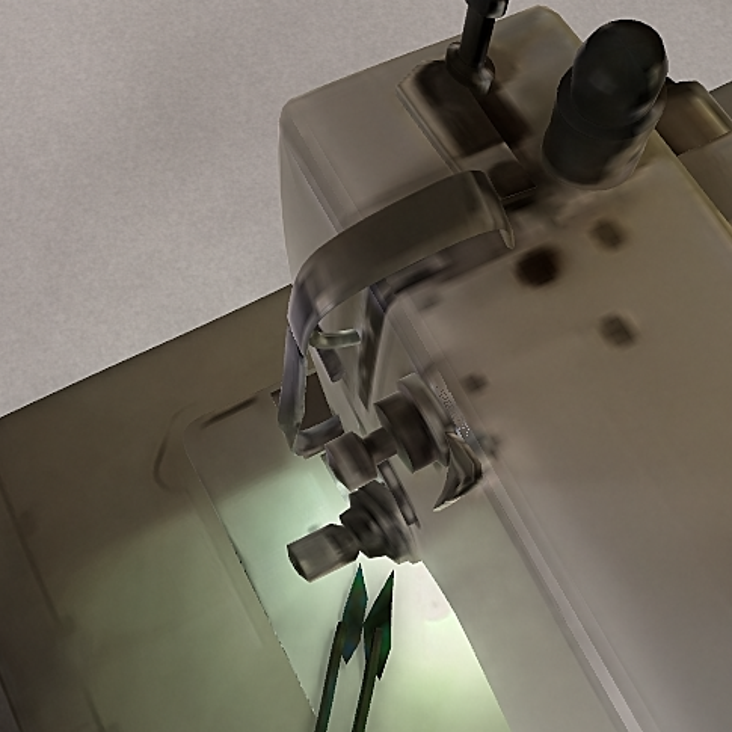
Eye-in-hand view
| depth to the spot at pixel (269, 121) (centimeters) | 46.9 |
| the spot at pixel (112, 341) z distance from camera (centimeters) | 41.5 |
| spatial distance the dark green thread snips at (344, 637) to the spot at pixel (112, 341) (centimeters) | 17.6 |
